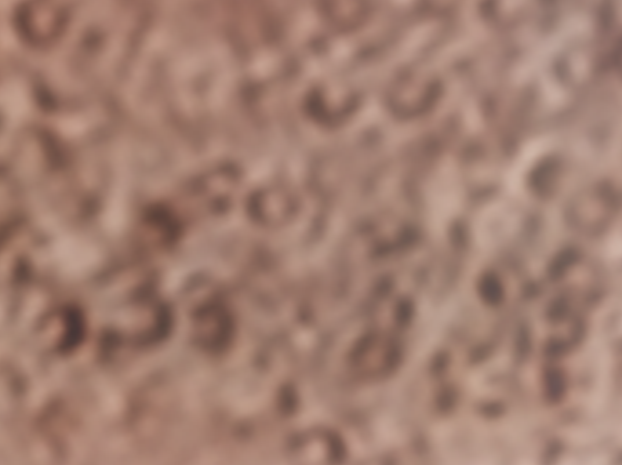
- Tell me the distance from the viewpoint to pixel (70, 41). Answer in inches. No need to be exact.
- 5 inches
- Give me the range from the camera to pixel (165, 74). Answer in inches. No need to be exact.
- 5 inches
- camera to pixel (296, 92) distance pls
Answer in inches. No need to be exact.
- 5 inches
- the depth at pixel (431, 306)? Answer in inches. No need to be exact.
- 5 inches
